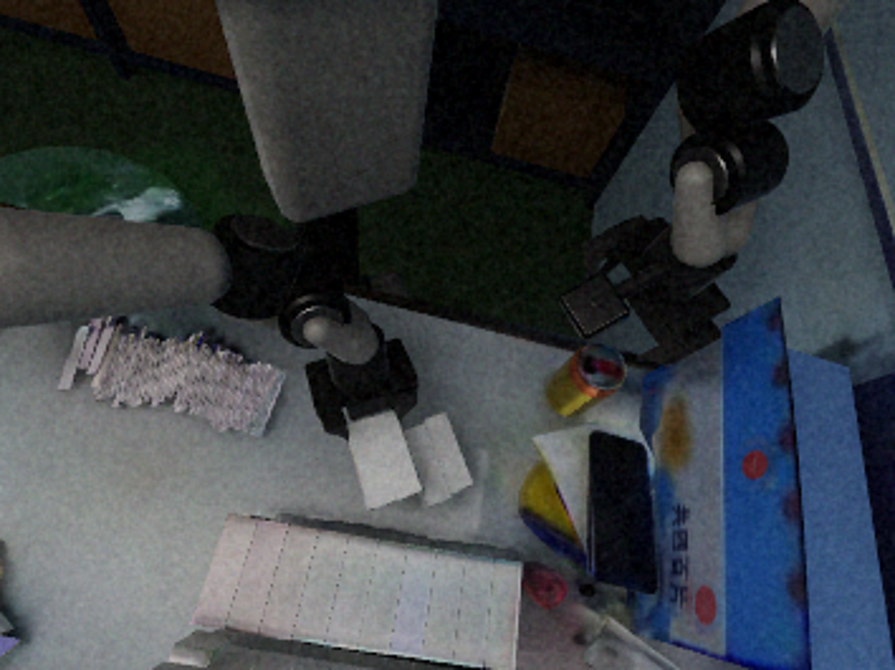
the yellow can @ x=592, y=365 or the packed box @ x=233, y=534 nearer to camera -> The packed box, by the look of it.
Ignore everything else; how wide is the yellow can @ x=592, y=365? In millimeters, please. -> About 64 mm.
